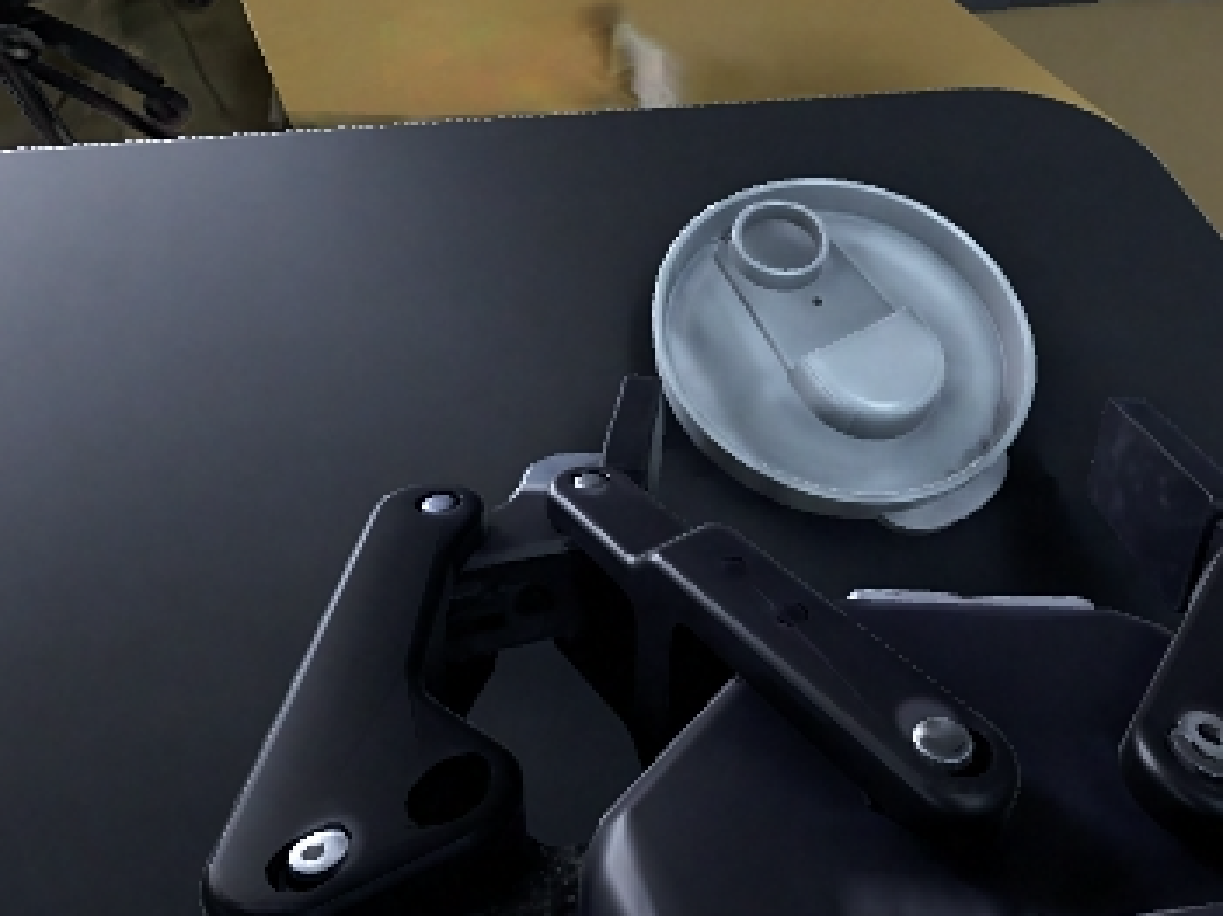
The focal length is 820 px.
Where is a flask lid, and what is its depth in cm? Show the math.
Location: (824, 374)
Edge pixels: (651, 304), (1031, 393)
Span in the image = √((1031 - 651)² + (393 - 304)²) = 390 px
Real span ≈ 8.6 cm
Depth = focal length × real span / span in the image = 820 × 8.6 / 390 = 18.1 cm
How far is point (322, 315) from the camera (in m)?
0.199
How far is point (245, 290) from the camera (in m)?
0.203
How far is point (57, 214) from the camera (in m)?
0.216
